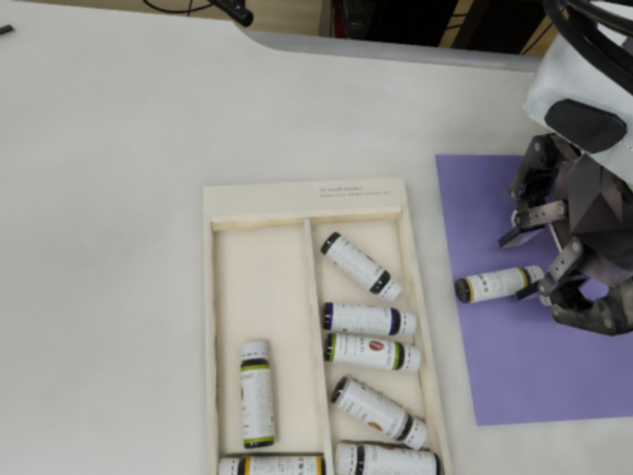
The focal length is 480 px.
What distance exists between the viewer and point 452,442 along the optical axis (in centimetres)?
39.3

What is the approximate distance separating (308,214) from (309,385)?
0.475ft

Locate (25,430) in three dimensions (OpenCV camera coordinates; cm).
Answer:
(-22.0, 14.6, 37.0)

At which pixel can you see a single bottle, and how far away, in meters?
(465,286), 0.417 meters

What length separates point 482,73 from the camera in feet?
1.76

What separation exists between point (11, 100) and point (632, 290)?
0.54 m

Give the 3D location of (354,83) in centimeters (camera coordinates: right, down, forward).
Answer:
(4.1, -16.6, 51.4)

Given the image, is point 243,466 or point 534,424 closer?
point 243,466

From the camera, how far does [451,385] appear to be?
0.41 meters

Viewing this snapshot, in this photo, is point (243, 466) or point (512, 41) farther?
point (512, 41)

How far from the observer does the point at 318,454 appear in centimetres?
38.0

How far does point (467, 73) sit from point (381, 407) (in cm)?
37.5

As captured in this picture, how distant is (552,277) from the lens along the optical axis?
1.073 ft

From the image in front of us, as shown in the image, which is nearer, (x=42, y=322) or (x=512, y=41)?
(x=42, y=322)

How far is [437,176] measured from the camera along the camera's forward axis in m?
0.48

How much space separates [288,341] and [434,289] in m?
0.14

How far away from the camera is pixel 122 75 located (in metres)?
0.49

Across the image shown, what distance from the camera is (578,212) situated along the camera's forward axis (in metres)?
0.26
